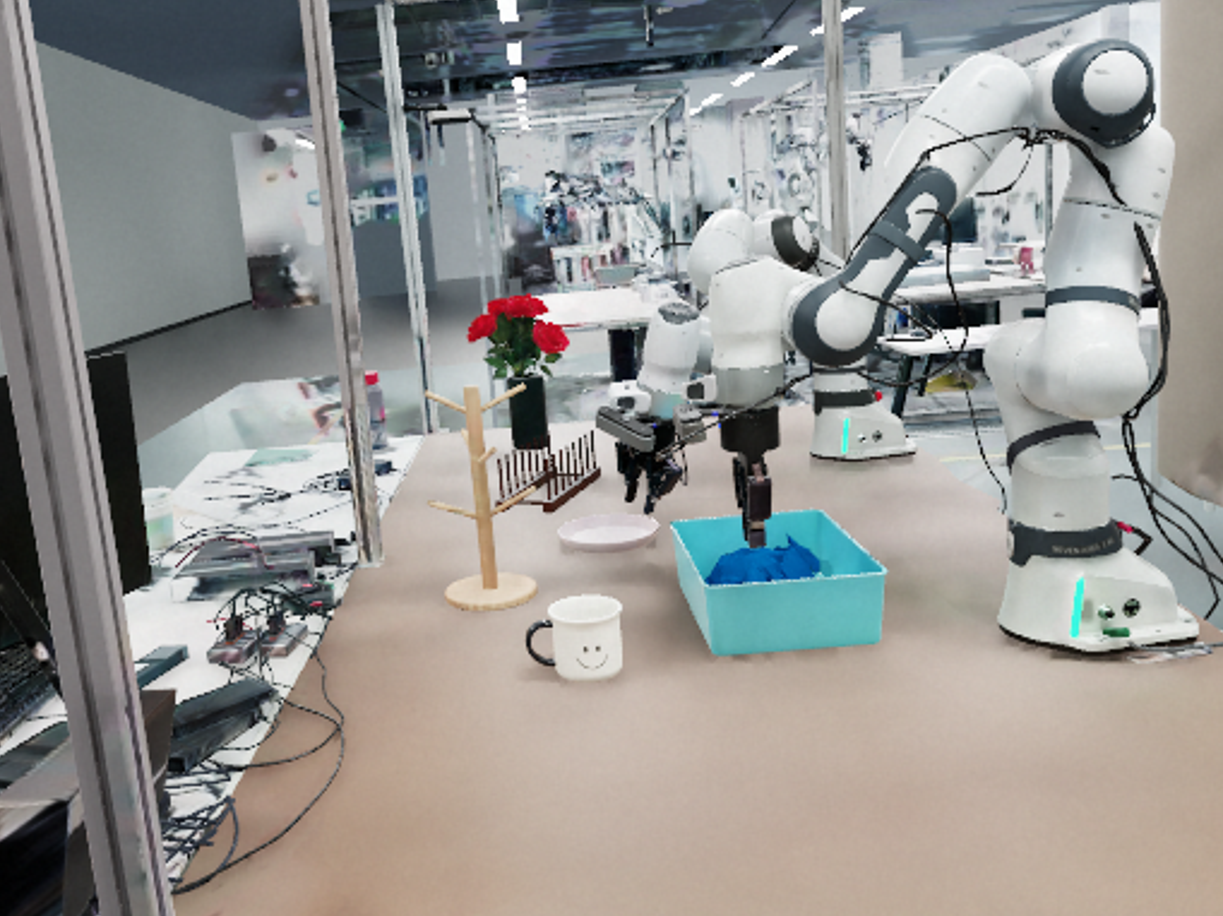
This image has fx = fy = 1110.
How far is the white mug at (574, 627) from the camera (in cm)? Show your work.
Physical size ~ 11.9 cm
Edges: (574, 596), (574, 682)
Size in the image = 682 - 596 = 86 px
Depth = focal length * physical size / size in the image = 1110 * 11.9 / 86 = 153.6 cm
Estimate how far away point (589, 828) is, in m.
1.088
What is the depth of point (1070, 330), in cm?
129.3
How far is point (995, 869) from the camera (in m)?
0.966
